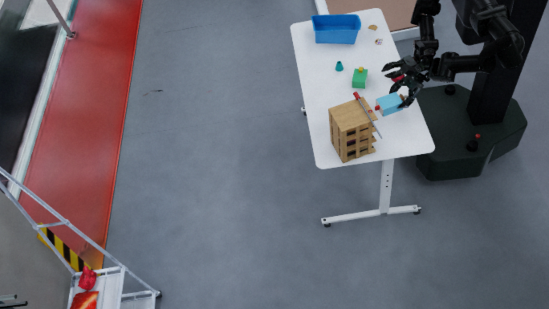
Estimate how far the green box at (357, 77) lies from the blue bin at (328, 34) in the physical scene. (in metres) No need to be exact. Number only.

0.4

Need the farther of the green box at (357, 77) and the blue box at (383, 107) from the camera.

green box

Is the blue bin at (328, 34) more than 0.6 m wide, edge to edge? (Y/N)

N

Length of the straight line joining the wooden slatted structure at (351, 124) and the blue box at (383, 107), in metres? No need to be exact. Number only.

0.2

